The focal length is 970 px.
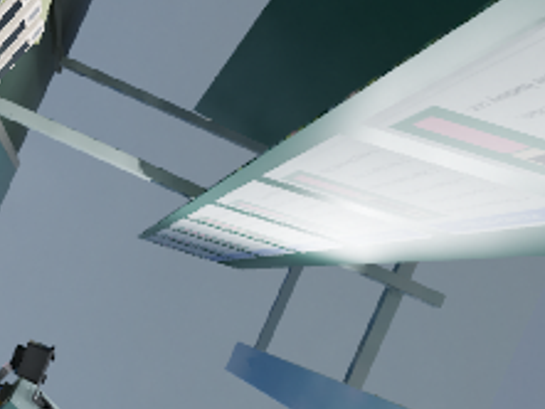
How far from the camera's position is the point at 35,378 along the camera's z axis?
0.607m

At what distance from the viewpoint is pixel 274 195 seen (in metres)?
1.162

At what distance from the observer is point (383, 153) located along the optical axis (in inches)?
30.71

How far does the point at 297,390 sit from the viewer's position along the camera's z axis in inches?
77.71

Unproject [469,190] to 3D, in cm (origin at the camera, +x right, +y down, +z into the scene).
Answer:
(15.3, -0.9, 83.1)

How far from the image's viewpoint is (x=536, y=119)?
58.6 centimetres

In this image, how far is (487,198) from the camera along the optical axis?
84.2cm

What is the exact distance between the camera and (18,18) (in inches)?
40.92

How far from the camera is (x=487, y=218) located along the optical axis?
93.0 cm

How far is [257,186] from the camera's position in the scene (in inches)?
44.21
